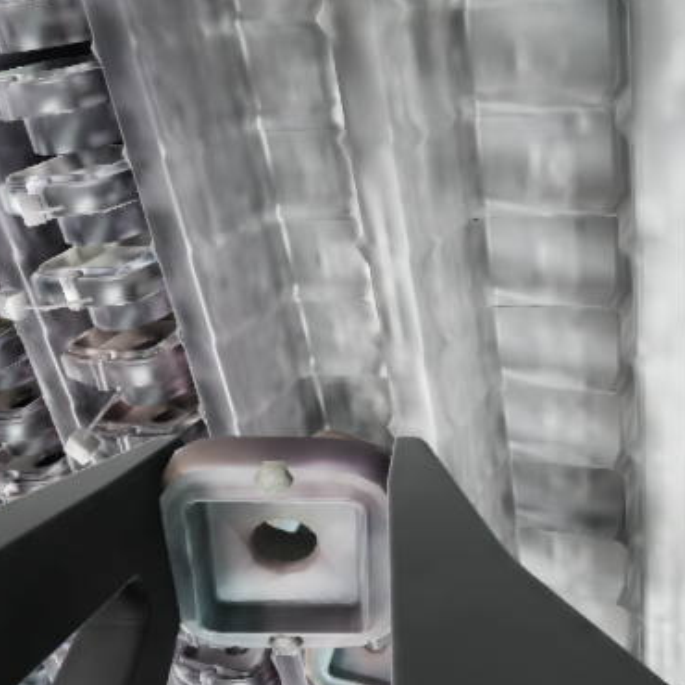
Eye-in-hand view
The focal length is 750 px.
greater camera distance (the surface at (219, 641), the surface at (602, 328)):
the surface at (602, 328)
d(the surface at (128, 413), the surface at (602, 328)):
8.7 centimetres
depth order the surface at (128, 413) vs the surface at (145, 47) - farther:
the surface at (128, 413)
